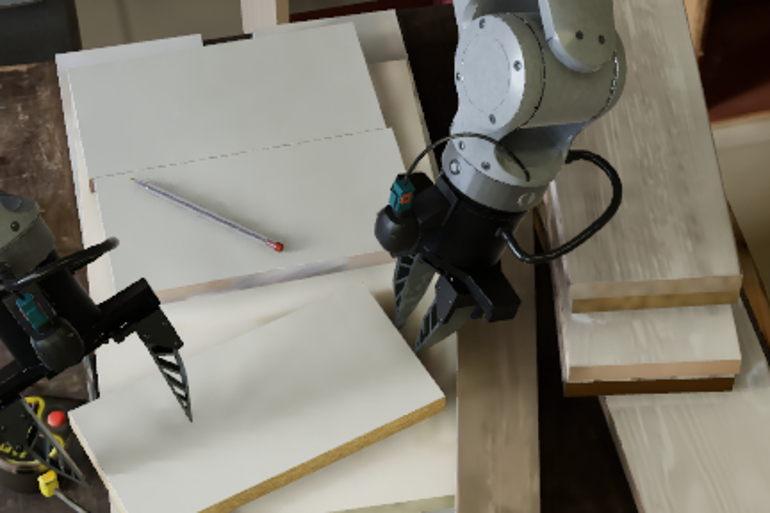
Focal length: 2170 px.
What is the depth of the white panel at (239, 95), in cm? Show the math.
Physical size ~ 24.1 cm
Opposite edges: (78, 131), (366, 67)
Size in the image = sqrt((366 - 78)**2 + (131 - 67)**2) = 295 px
Distance from the camera = focal length * physical size / size in the image = 2170 * 24.1 / 295 = 177.3 cm
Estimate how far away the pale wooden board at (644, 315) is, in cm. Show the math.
Physical size ~ 12.8 cm
Opposite edges: (559, 319), (732, 311)
Size in the image = sqrt((732 - 559)**2 + (319 - 311)**2) = 173 px
Distance from the camera = focal length * physical size / size in the image = 2170 * 12.8 / 173 = 160.6 cm
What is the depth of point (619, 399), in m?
1.593
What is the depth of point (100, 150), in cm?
172.4
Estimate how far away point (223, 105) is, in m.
1.756
